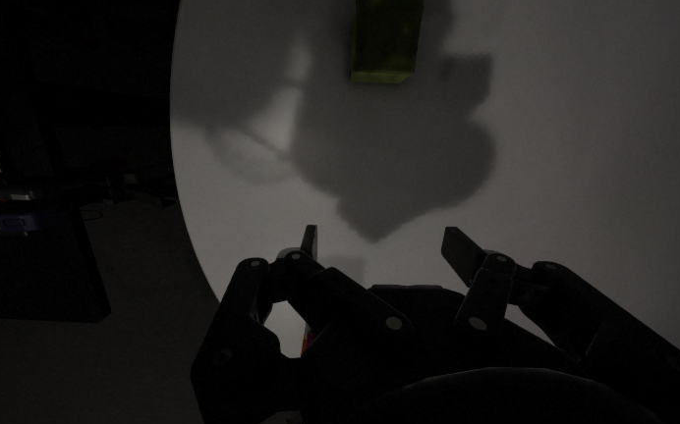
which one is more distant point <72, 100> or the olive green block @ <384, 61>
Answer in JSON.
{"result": "point <72, 100>"}
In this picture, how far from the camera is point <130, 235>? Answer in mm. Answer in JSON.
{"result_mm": 1113}
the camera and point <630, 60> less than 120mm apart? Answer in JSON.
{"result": false}
